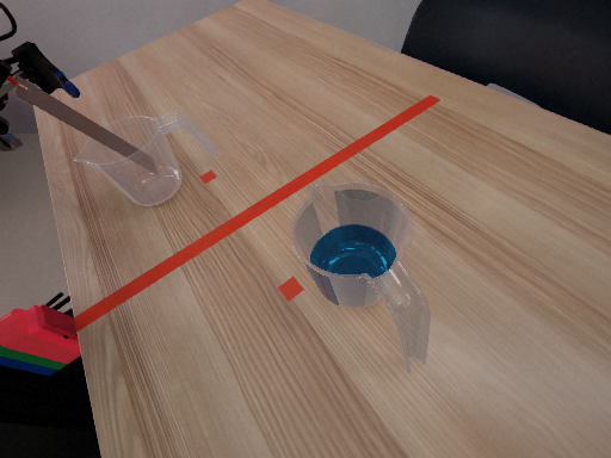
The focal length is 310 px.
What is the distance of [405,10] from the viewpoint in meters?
1.017

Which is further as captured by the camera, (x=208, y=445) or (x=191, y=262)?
(x=191, y=262)

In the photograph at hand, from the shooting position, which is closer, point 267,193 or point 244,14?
point 267,193

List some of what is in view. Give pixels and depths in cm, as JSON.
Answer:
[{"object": "thin rectangular slab", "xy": [60, 112], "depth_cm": 31.5}, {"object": "empty clear measuring cup", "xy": [143, 181], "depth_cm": 37.1}]

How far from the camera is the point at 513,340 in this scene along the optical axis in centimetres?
25.1

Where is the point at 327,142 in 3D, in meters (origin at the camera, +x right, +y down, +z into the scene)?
(0.031, -0.121, 0.432)

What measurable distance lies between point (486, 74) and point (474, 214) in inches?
13.40

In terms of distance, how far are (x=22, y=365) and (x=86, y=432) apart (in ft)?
0.852

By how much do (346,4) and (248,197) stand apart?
989mm

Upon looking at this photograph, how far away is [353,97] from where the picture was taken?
1.588ft

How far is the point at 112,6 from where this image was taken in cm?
124.7

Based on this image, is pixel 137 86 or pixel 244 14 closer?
pixel 137 86

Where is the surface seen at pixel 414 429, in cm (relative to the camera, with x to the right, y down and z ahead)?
(8.1, 14.8, 22.8)

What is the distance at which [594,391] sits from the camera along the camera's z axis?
22.3cm

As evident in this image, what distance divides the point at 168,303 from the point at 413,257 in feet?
0.846

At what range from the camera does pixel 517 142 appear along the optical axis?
1.221 feet

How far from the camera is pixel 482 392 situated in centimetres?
23.4

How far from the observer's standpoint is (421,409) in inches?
9.25
